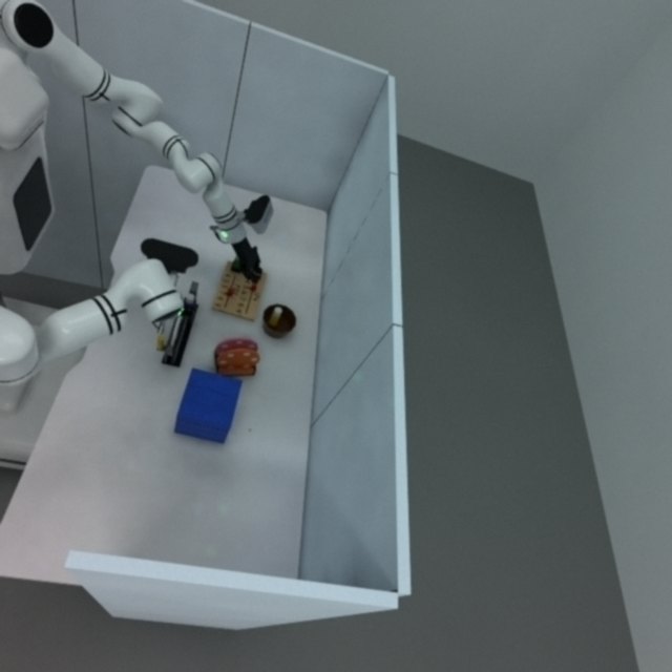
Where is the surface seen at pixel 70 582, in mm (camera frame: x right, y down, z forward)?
(-500, 464, 926)

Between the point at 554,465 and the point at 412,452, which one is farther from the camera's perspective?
the point at 554,465

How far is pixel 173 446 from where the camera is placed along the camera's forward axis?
1.112 m

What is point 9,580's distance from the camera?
58.69 inches

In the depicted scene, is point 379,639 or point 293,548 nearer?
point 293,548

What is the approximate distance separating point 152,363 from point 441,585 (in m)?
1.435

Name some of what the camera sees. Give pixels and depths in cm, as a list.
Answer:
- tub [285, 323]: 137.4 cm
- orange disc [228, 358]: 118.8 cm
- box [206, 400]: 107.4 cm

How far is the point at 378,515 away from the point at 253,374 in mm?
619

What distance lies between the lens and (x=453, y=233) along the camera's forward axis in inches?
119.58

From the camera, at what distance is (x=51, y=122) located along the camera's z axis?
1.411 metres

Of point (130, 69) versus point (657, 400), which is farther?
point (657, 400)

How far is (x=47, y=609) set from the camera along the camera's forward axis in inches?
58.45

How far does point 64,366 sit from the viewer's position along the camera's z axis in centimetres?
155.8

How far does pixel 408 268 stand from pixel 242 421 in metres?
1.783

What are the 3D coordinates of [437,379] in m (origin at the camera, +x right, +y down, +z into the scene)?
(0.499, 0.214, 2.417)

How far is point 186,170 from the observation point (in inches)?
41.05

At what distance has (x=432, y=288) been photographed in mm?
2732

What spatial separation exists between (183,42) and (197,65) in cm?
6.1
